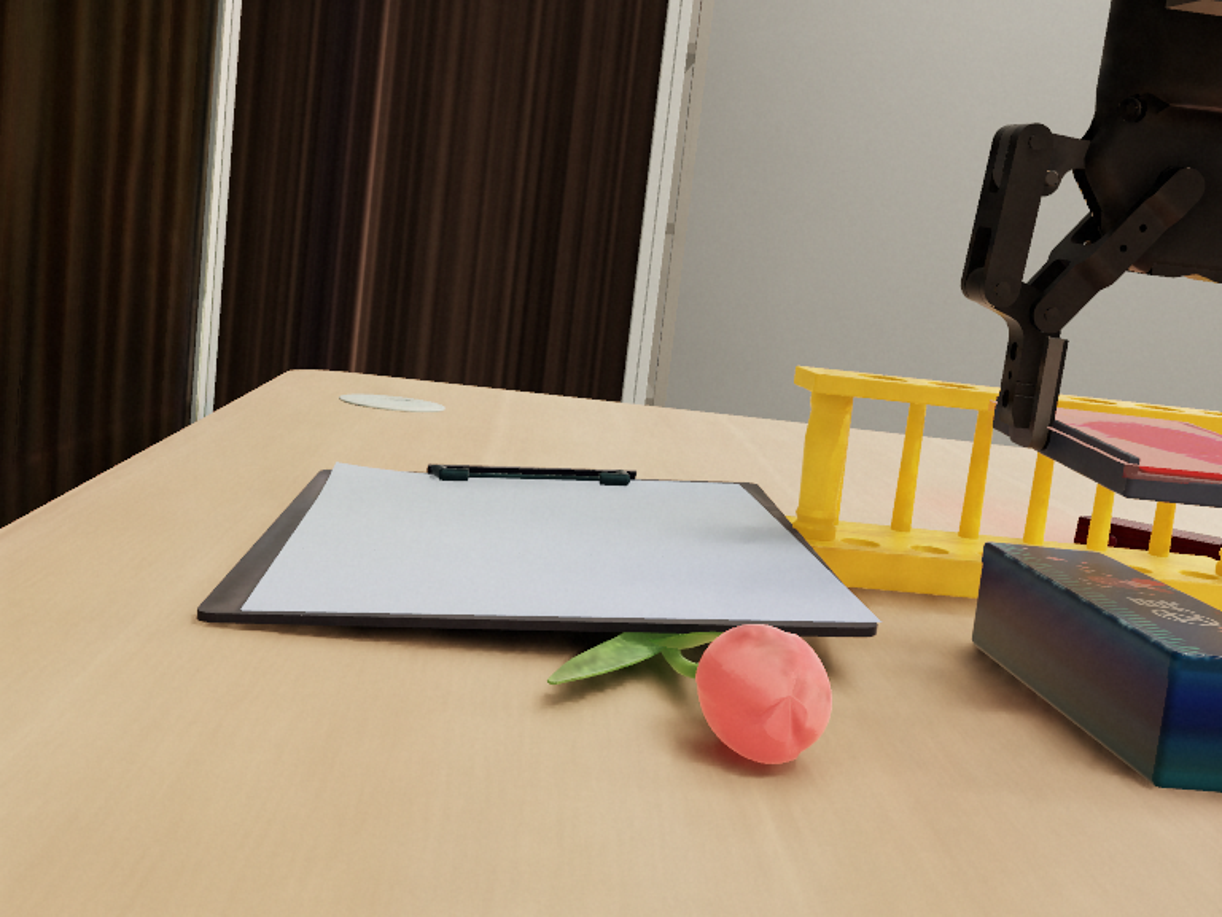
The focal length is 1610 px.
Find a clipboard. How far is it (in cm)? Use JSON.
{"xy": [360, 559], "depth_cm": 59.7}
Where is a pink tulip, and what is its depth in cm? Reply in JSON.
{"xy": [762, 688], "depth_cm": 41.8}
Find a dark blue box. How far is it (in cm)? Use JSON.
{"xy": [1066, 613], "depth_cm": 52.2}
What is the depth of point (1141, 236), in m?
0.52
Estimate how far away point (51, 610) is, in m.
0.51
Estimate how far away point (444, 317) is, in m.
2.08
